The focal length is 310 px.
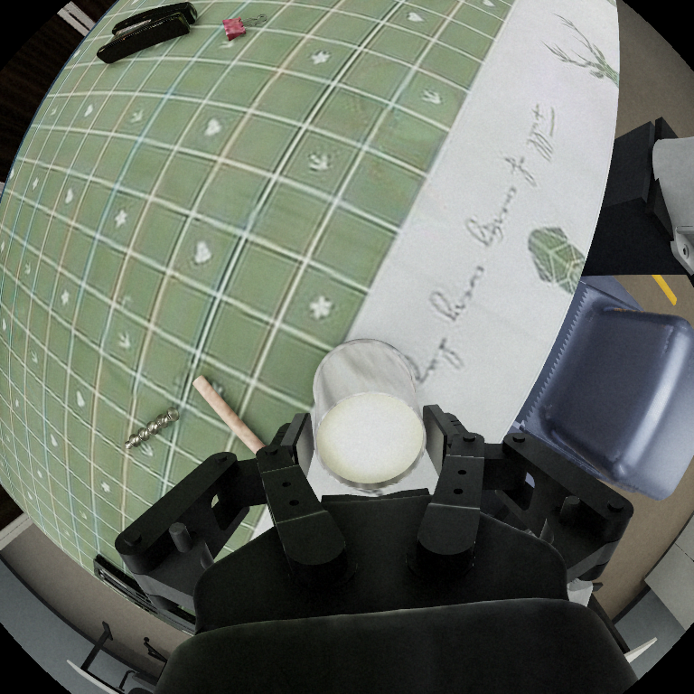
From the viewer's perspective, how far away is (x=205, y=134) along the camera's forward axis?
0.186 m

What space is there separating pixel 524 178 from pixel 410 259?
12.1 centimetres

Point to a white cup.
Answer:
[370,427]

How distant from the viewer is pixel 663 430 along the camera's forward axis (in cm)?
19.3

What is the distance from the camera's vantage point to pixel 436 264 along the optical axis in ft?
0.658

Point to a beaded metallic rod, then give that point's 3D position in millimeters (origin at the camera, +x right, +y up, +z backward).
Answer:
(153,426), at (-166, -68, -219)

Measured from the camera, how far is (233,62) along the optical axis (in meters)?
0.172

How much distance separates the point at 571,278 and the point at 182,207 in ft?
1.038

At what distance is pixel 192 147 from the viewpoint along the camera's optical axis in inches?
7.39

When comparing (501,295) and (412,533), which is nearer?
(412,533)

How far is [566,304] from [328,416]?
208 mm

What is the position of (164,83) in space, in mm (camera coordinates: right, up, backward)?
(-173, 249, -174)

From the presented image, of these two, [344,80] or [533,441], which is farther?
[344,80]

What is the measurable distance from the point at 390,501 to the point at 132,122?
34.9cm

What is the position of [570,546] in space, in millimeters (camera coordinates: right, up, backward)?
(56, -50, -50)

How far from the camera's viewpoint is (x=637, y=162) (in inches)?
7.40

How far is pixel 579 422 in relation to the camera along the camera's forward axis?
29.7cm

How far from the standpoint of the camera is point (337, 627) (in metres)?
0.020

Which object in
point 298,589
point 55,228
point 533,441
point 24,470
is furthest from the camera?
point 24,470
